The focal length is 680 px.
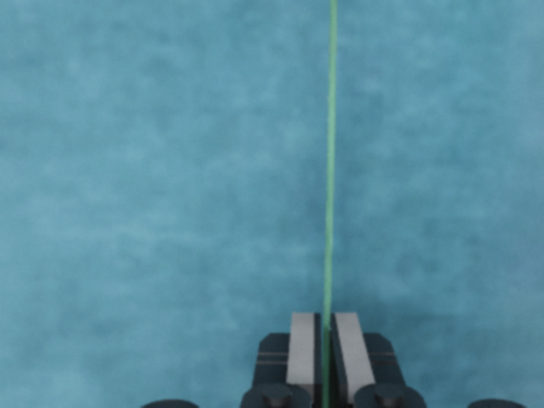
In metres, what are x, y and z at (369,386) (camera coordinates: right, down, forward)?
(0.017, 0.033, 0.120)

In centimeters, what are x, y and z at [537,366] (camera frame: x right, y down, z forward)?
(7.6, 4.6, 19.1)

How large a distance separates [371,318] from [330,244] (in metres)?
0.051

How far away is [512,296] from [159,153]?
0.105 meters

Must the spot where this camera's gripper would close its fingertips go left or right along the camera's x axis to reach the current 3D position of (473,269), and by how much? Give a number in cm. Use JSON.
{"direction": "right", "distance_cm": 4.4}

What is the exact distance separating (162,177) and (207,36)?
3.9 centimetres

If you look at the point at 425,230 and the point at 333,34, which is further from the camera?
the point at 425,230

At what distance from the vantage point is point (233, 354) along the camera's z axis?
194 millimetres

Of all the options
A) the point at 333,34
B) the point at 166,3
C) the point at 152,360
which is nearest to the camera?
the point at 333,34

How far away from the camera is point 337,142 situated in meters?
0.180

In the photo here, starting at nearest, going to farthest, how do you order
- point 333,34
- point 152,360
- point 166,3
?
point 333,34
point 166,3
point 152,360

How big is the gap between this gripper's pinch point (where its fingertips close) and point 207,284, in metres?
0.048

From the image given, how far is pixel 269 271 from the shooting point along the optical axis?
0.616 ft

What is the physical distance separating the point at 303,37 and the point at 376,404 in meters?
0.098

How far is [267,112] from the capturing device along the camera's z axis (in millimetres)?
179

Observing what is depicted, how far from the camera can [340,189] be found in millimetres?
182

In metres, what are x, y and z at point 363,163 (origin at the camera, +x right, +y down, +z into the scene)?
(0.024, -0.011, 0.180)

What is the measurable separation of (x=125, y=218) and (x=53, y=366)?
4.9 centimetres

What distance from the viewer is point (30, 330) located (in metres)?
0.194

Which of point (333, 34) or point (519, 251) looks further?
point (519, 251)

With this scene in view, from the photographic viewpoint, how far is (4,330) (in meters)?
0.195

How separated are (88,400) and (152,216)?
0.059m

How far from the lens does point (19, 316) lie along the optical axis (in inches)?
7.62

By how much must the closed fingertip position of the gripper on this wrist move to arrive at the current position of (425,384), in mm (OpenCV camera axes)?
(32, 15, 38)

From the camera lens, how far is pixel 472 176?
0.180 metres
